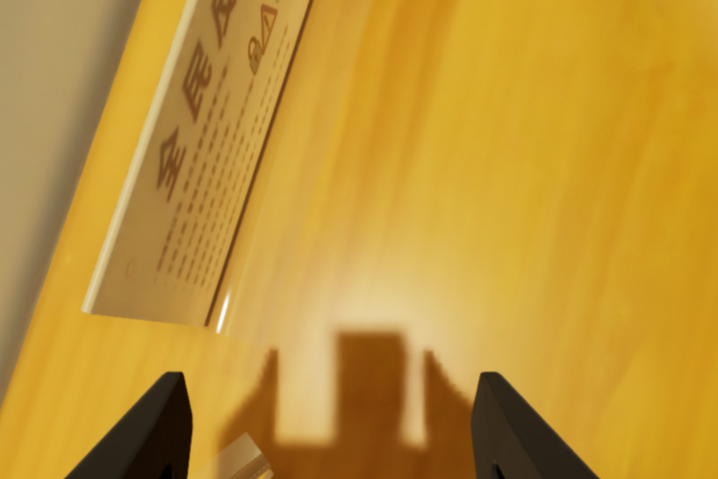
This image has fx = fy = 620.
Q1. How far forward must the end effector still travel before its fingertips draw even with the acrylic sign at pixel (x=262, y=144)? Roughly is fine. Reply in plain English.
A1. Only counting the approach direction, the acrylic sign at pixel (x=262, y=144) is forward of the fingertip plane by 6 in.

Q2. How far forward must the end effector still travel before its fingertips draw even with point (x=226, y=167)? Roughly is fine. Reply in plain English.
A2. Only counting the approach direction, point (x=226, y=167) is forward of the fingertip plane by 4 in.

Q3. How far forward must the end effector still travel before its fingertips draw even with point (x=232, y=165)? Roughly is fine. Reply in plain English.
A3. Only counting the approach direction, point (x=232, y=165) is forward of the fingertip plane by 5 in.

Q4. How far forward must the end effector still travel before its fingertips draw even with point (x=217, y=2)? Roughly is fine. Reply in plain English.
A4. Only counting the approach direction, point (x=217, y=2) is forward of the fingertip plane by 4 in.

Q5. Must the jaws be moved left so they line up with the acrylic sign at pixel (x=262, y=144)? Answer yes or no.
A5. yes

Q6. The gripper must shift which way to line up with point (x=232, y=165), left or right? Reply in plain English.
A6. Aligning the TCP with point (x=232, y=165) requires a shift to the left.

